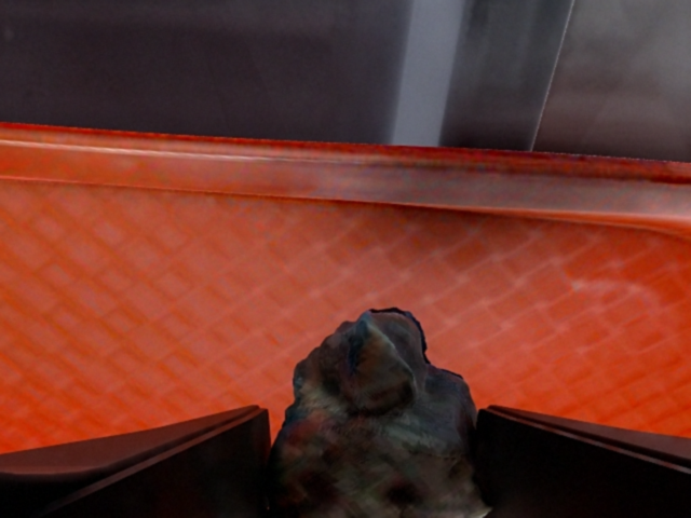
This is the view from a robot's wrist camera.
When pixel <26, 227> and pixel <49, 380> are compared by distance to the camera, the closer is pixel <26, 227>.
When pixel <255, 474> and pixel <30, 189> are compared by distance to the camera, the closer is pixel <255, 474>.
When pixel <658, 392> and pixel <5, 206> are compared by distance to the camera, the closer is pixel <5, 206>.
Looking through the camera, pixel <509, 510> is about 8.4 centimetres away.
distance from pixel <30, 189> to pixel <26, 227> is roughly 0.9 centimetres
